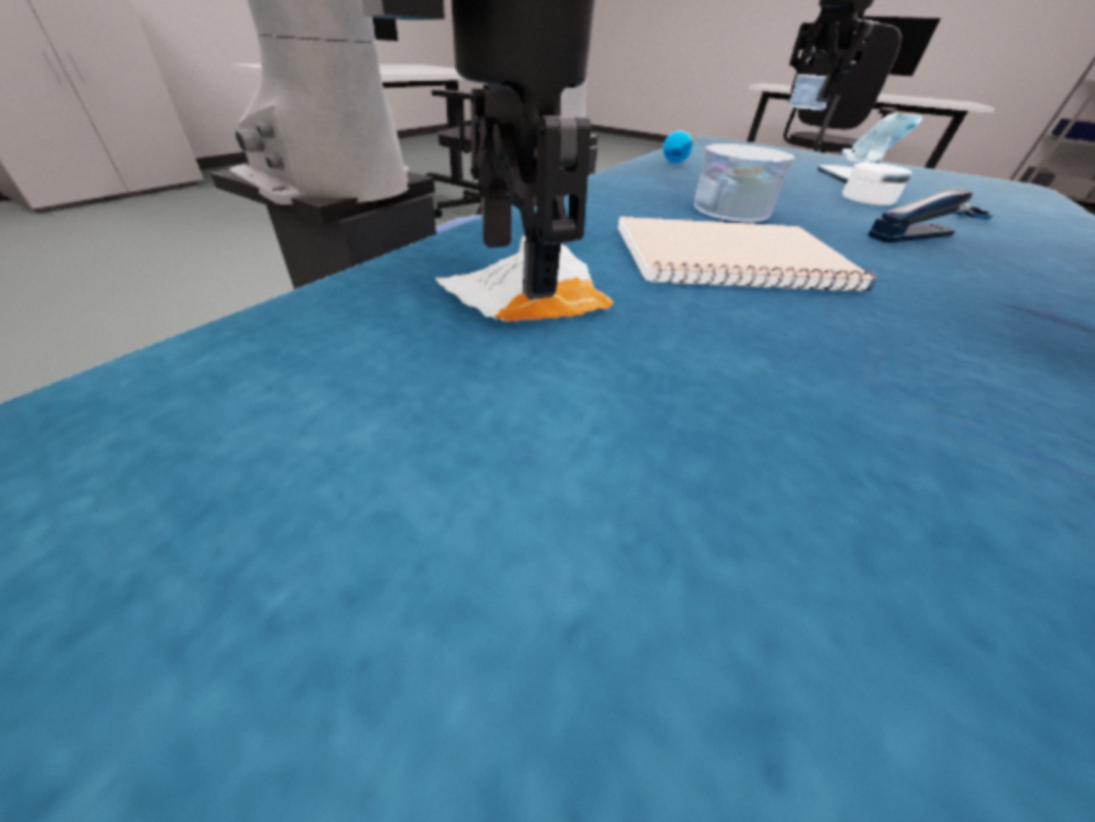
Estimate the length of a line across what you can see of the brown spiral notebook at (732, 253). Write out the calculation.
Actual span ~ 21.0 cm
Edge pixels: (628, 248), (847, 259)
Span in the image = sqrt((847 - 628)**2 + (259 - 248)**2) = 219 px
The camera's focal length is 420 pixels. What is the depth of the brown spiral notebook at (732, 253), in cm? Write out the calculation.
Distance = focal length * actual span / span in the image = 420 * 21.0 / 219 = 40.3 cm
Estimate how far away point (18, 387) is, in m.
1.29
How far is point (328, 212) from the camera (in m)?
0.44
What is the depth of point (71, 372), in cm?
135.9
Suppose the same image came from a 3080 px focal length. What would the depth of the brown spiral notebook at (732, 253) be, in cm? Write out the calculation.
Distance = focal length * actual span / span in the image = 3080 * 21.0 / 219 = 295.3 cm
